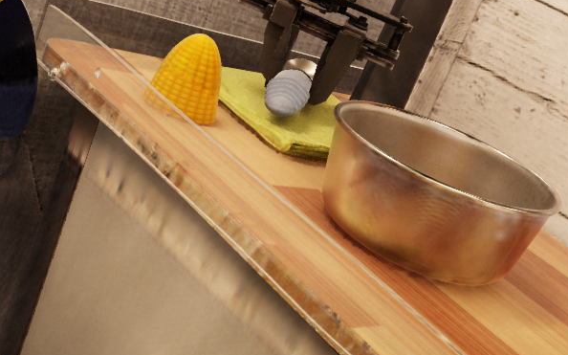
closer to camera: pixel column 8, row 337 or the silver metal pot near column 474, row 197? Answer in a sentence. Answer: Comparing pixel column 8, row 337 and the silver metal pot near column 474, row 197, the smaller distance from the camera belongs to the silver metal pot near column 474, row 197.
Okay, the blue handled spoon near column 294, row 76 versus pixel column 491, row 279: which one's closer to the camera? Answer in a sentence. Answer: Out of the blue handled spoon near column 294, row 76 and pixel column 491, row 279, closest to the camera is pixel column 491, row 279.
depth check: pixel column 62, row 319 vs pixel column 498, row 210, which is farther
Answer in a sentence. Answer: Of pixel column 62, row 319 and pixel column 498, row 210, the one sitting further away is pixel column 62, row 319.
